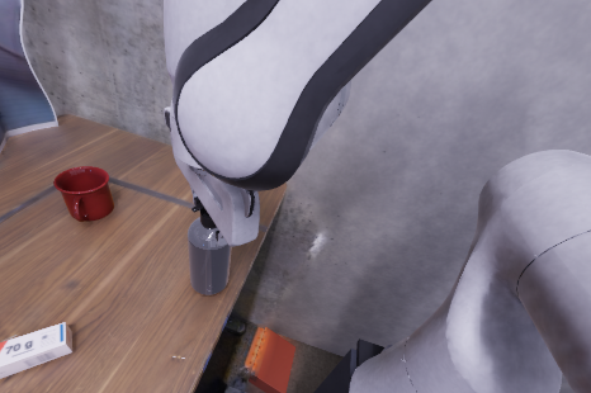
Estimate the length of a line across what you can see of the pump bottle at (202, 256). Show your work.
Actual span: about 6.5 cm
Endpoints: (188, 256), (230, 256)
Span in the image = 230 - 188 = 42 px
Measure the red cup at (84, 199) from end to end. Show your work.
Actual span: about 11.5 cm
Endpoints: (78, 167), (89, 221)
Span in the image = sqrt((89 - 78)^2 + (221 - 167)^2) = 55 px
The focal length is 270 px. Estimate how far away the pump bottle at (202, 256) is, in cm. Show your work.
Distance = focal length * actual span / span in the image = 270 * 6.5 / 42 = 41.8 cm
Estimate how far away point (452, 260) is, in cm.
84.4
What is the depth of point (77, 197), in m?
0.51
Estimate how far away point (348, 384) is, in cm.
43.1
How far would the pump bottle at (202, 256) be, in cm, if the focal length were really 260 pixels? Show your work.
Distance = focal length * actual span / span in the image = 260 * 6.5 / 42 = 40.2 cm
